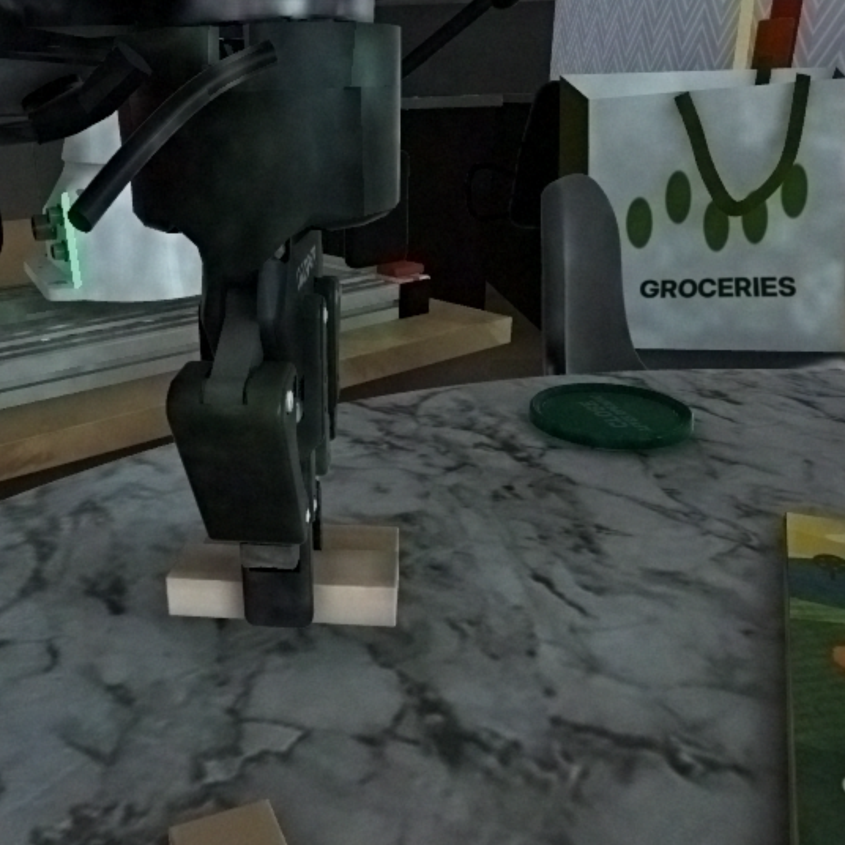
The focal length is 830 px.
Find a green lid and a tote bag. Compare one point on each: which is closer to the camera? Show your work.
Green lid: at (626, 428), depth ≈ 44.7 cm
Tote bag: at (743, 166), depth ≈ 138.2 cm
Depths: 44.7 < 138.2
Closer to the camera: green lid
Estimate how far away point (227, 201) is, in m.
0.199
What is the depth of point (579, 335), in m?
1.198
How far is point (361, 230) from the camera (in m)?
0.797
